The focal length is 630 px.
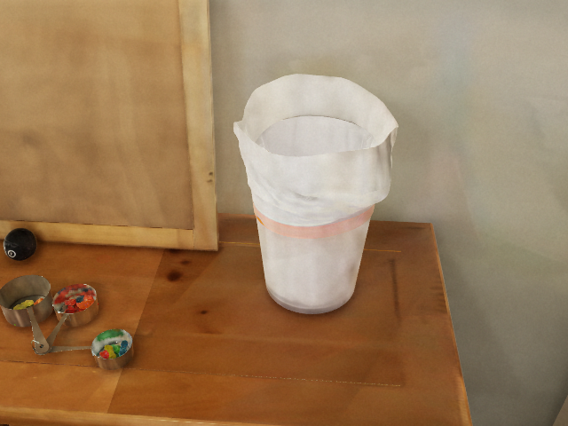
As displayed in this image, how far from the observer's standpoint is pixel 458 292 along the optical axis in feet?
4.541

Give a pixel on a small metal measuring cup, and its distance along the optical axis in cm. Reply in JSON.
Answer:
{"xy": [95, 347], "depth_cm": 96.4}

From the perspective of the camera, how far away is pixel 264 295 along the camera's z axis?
1.080 meters

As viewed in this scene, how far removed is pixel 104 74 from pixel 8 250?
372 mm

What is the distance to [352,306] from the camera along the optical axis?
3.483ft

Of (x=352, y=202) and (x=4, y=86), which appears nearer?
(x=352, y=202)

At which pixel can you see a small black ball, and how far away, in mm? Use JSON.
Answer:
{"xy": [23, 238], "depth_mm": 1132}

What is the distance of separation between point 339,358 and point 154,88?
0.522 m

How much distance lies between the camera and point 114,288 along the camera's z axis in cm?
109.2

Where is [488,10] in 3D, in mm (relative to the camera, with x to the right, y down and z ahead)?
(329, -327, 1026)

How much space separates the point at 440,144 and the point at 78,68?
25.61 inches

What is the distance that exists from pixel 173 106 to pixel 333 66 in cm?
28.6

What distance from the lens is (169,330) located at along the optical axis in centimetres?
101.4

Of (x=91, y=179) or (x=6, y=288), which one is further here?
(x=91, y=179)

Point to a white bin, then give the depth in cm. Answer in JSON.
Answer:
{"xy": [303, 153], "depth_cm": 105.4}

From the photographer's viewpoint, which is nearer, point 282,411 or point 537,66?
point 282,411

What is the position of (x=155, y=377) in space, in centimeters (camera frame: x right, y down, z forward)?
(-19.1, 24.5, 93.7)

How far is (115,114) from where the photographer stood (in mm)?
1054

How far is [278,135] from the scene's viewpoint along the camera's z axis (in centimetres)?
102.1

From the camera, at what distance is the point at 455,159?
119.1cm
